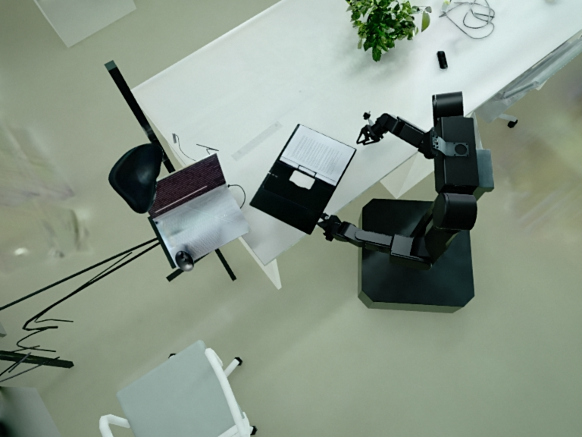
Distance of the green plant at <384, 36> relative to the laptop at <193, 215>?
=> 1.25 m.
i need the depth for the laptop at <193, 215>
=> 2.02 m.
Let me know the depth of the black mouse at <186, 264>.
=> 1.92 m.
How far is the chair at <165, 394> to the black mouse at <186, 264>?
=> 0.68 m.
